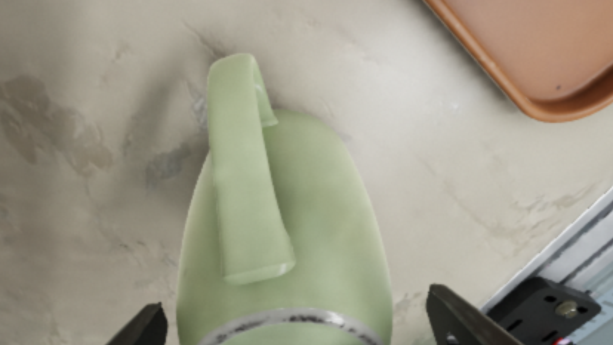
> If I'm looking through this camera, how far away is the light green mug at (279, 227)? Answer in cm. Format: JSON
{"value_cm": 8.0}
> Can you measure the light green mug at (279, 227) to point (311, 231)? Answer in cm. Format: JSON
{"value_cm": 1.1}
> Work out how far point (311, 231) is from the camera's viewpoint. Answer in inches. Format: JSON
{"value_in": 3.4}
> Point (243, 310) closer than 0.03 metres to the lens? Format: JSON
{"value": false}
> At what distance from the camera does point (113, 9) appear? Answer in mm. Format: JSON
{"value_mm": 124}
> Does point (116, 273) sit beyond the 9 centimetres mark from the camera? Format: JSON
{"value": true}
